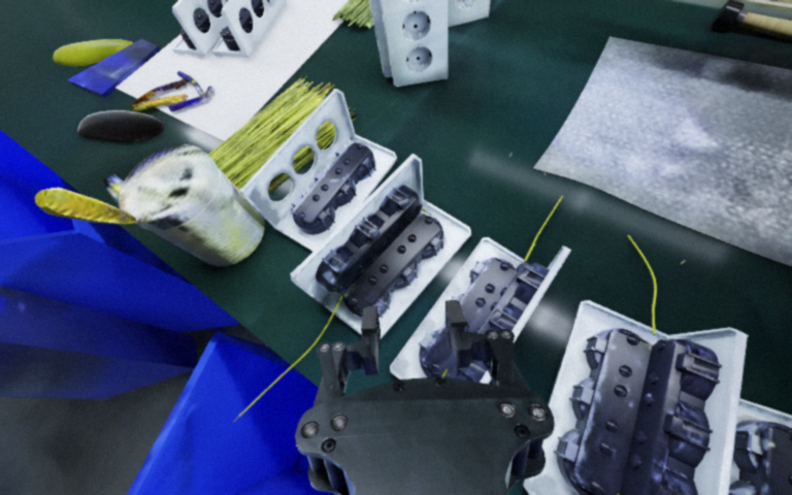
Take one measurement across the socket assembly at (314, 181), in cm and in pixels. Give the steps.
True span ≈ 18.2 cm
Edge pixels: (272, 226), (357, 136)
Span in the image = sqrt((357 - 272)^2 + (226 - 136)^2) = 124 px
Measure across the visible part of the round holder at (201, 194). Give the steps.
True span ≈ 9.2 cm
Edge pixels: (157, 233), (223, 174)
Span in the image = sqrt((223 - 157)^2 + (233 - 174)^2) = 89 px
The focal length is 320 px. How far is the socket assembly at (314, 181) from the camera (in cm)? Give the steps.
Distance = focal length * true span / span in the image = 320 * 18.2 / 124 = 47.0 cm
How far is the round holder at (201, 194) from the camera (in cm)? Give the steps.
Distance = focal length * true span / span in the image = 320 * 9.2 / 89 = 33.1 cm
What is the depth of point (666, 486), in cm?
22.0
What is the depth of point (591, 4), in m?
0.547
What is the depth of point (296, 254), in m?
0.418
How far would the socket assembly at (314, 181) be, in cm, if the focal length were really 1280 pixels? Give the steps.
Distance = focal length * true span / span in the image = 1280 * 18.2 / 124 = 187.9 cm
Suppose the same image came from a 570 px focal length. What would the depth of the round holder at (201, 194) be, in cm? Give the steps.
Distance = focal length * true span / span in the image = 570 * 9.2 / 89 = 58.9 cm
